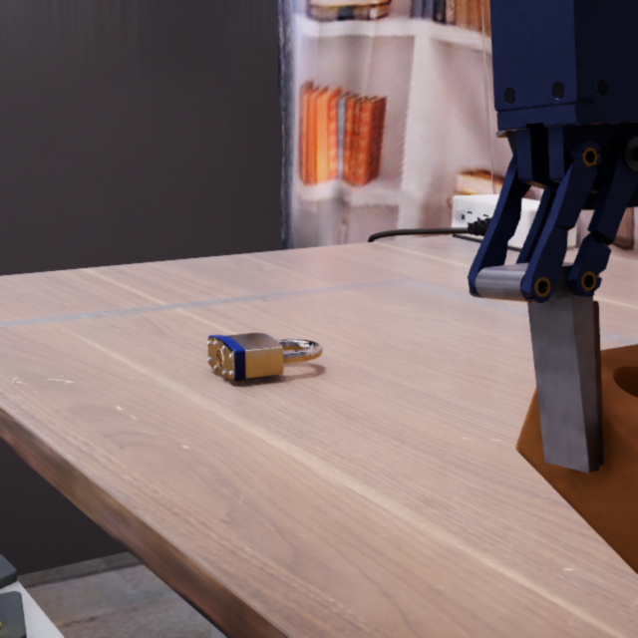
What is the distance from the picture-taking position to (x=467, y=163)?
156.8 cm

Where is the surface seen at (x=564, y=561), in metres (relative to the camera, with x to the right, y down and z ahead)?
(0.109, 0.108, 0.581)

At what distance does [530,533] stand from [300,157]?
1179 mm

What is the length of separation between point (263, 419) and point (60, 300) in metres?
0.411

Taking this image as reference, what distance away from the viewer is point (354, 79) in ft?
5.316

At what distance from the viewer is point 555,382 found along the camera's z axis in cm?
42.0

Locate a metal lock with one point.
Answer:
[250,357]

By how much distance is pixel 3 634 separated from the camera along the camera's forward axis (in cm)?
172.2

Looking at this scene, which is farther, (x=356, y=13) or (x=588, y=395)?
(x=356, y=13)

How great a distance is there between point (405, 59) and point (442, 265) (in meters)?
0.370

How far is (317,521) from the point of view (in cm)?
62.9

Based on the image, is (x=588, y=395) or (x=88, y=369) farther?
(x=88, y=369)

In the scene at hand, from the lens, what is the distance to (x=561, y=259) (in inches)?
15.60

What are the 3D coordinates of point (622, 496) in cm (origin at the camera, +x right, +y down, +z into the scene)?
(9.6, 5.6, 41.3)

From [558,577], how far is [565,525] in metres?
0.063

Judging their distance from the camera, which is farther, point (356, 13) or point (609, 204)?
point (356, 13)

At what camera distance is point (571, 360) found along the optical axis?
41.1 centimetres

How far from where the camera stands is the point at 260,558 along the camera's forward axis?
584mm
